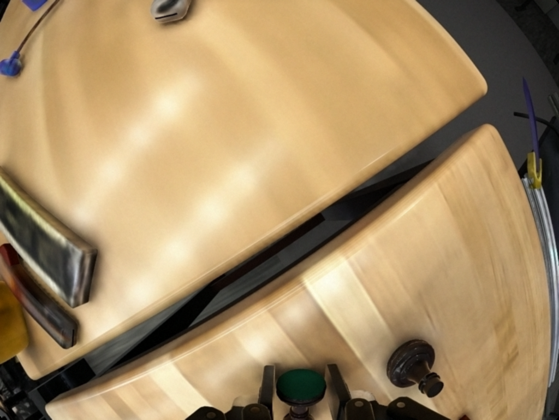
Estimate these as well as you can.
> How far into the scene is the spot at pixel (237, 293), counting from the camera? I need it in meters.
1.046
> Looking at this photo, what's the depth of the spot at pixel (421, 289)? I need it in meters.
0.128
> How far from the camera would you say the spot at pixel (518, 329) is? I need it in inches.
4.9
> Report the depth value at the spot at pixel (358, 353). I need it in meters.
0.126
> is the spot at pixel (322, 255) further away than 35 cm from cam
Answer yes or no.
no
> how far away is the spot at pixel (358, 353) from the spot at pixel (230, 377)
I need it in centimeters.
8.3
